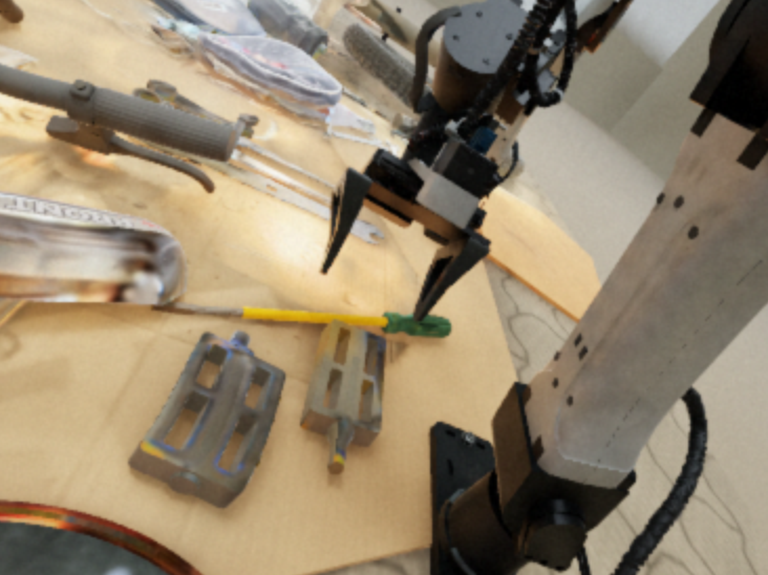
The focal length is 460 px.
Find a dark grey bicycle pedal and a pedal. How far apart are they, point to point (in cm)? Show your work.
Dark grey bicycle pedal: at (227, 391), depth: about 31.7 cm
Pedal: at (349, 427), depth: about 35.1 cm
Offset across the image: about 8.6 cm
Depth offset = 35.1 - 31.7 = 3.4 cm
Straight-line distance = sqrt(offset across the image^2 + depth offset^2) = sqrt(8.6^2 + 3.4^2) = 9.2 cm
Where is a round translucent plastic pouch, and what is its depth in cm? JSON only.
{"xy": [267, 72], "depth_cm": 74.7}
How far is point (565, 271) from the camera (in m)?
1.00
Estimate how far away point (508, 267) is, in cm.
82.7
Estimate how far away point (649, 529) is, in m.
0.24
